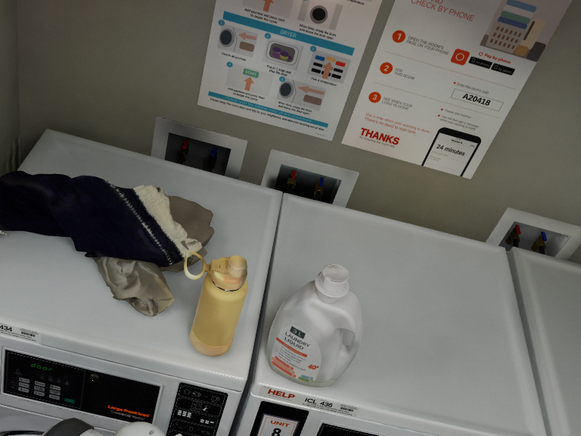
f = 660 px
Question: What depth does the camera see the surface at 203,241 at? Report lengths in cm. Round it. Write numbers in words.
Answer: one hundred fifty-nine centimetres

Question: Please tell me the depth of the yellow water bottle at pixel 214,325 as seen from the camera. Report lengths in cm. Round it. Write numbers in words.
Answer: one hundred thirty-four centimetres

Question: Say the depth of the black control panel at pixel 128,404. Report lengths in cm. Round it. Write numbers in words.
Answer: one hundred forty-five centimetres

Question: Between the white laundry detergent bottle at pixel 329,309 and the navy blue cloth at pixel 147,216, which is at greater depth?
Answer: the navy blue cloth

Question: Determine whether the grey beige cloth at pixel 141,289 is positioned at a distance of less than 280 centimetres from the camera.
Answer: yes

